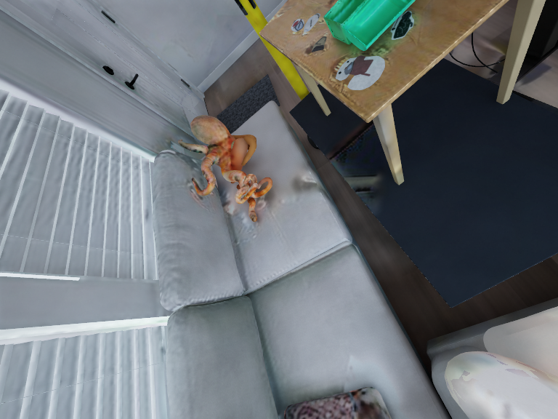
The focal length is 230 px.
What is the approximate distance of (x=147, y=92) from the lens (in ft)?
5.948

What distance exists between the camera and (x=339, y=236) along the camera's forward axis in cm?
99.3

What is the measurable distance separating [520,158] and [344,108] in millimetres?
686

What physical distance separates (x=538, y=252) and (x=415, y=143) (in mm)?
494

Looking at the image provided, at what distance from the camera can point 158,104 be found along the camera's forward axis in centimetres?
185.8

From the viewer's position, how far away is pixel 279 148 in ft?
4.345

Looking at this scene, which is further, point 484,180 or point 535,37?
point 535,37

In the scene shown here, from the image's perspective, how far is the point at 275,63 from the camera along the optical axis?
2.281 meters

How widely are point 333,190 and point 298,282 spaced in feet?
2.445

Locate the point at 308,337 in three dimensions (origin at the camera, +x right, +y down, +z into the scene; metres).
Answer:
(0.119, 0.518, 0.937)

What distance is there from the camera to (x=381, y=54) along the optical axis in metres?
0.527

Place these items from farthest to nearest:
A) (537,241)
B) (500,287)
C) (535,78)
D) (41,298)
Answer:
(535,78), (500,287), (41,298), (537,241)

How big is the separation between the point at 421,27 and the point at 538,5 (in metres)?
0.277

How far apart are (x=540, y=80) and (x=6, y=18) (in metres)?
2.632

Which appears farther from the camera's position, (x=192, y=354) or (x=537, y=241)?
(x=192, y=354)

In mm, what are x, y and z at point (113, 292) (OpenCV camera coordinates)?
(-623, 314, 874)

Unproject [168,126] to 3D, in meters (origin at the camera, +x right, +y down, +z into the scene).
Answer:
(-0.861, -0.645, 1.814)

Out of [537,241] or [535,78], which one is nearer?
[537,241]

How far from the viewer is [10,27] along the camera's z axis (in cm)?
112.0

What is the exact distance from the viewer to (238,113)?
2347 mm

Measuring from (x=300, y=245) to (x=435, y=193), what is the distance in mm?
566

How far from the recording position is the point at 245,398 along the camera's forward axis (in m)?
0.825

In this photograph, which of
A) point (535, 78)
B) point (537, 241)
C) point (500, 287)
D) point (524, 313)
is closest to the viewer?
point (537, 241)
